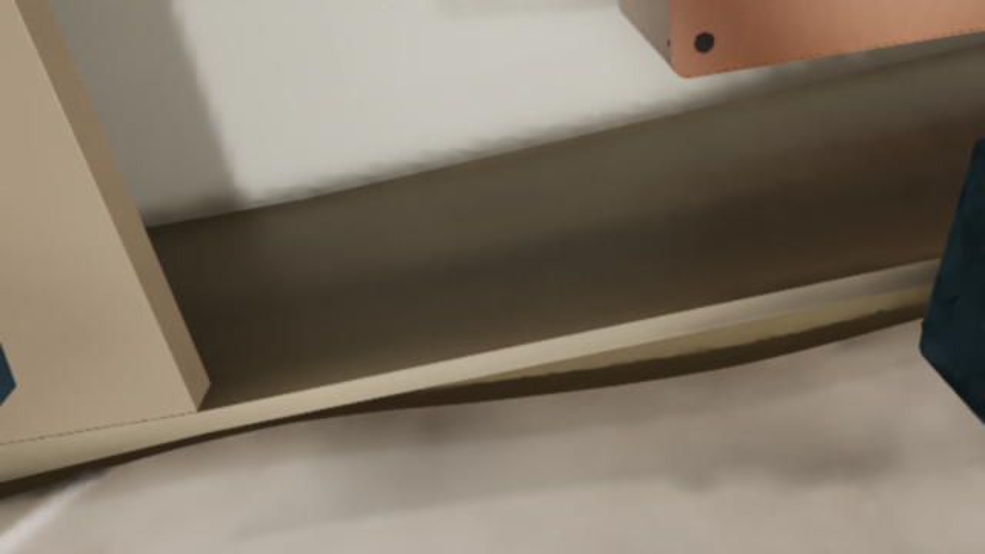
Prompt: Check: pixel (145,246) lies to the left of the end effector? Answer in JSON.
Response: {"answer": true}

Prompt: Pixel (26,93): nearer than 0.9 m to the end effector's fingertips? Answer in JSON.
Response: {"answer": true}

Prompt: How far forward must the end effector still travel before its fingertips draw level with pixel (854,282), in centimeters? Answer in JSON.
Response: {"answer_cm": 33.1}

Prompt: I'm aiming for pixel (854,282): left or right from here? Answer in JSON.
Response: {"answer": "right"}

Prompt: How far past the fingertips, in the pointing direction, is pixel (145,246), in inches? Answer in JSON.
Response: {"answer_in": 14.1}

